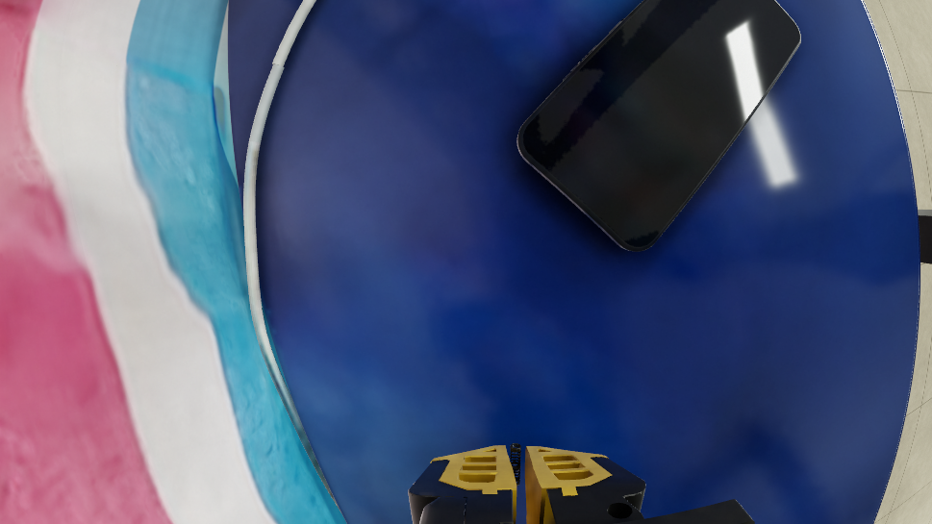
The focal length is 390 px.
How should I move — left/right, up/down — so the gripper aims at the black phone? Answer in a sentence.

The planar move that aligns the end effector with the black phone is 71mm to the right and 147mm up.

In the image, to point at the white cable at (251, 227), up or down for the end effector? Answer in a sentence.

Seen from the hand camera, aiming at the white cable at (251, 227) calls for a shift up.

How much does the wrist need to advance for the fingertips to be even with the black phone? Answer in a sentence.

Looking down the gripper's axis, the fingertips are behind the black phone by 13mm.

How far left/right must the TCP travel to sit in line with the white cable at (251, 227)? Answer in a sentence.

To line the gripper up with the white cable at (251, 227), it needs to move 131mm to the left.

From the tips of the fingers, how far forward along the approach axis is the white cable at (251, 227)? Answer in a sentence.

Counting only the direction the gripper points, the white cable at (251, 227) is ahead of the jaw tips by 37mm.

